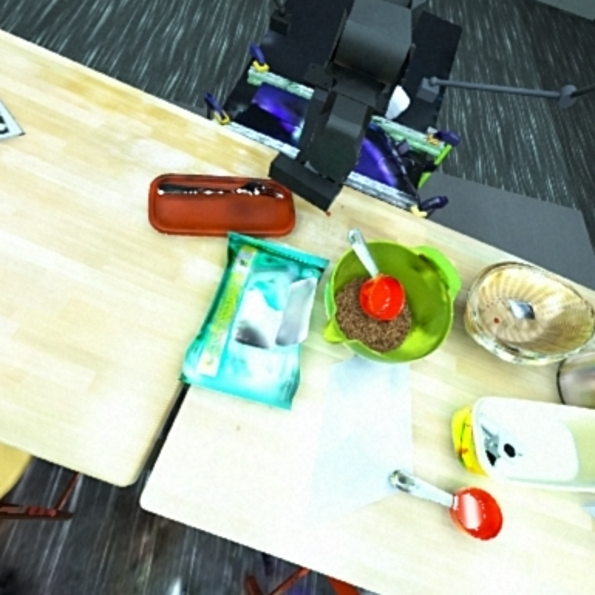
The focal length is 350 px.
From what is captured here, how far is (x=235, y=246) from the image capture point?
519 mm

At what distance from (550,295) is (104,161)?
78.7 cm

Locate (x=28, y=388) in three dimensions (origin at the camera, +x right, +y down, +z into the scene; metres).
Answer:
(-0.331, 0.113, 0.416)

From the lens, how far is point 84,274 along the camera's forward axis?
1.604 ft

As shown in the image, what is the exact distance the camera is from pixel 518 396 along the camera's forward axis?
0.573 m

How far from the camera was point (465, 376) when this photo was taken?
0.566 meters

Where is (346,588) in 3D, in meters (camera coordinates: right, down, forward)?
(0.119, 0.724, 0.855)

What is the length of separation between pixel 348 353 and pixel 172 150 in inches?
18.22

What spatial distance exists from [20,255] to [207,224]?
0.263 meters

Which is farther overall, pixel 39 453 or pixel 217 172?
pixel 217 172

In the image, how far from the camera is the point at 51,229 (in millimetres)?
505

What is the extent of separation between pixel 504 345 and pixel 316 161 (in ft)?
1.223

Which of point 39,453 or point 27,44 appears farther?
point 27,44

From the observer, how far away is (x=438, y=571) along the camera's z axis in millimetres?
441

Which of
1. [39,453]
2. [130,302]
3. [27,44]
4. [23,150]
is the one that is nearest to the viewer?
[39,453]

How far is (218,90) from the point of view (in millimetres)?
2081

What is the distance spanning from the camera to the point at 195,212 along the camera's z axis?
1.872 feet
